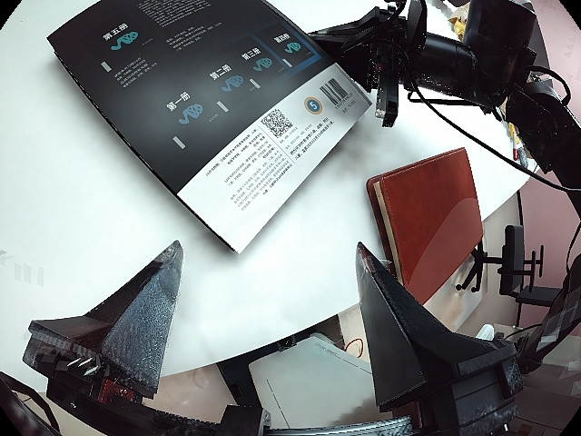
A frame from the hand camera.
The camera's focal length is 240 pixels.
Prompt: camera to point (136, 264) distance pls
Response: 13 cm

Prompt: Checking: how far is point (260, 282) from my camera right now?
Response: 17 cm

Prompt: depth of the chair at (516, 244) relative to the red book at (433, 232), how much more
Response: 92 cm

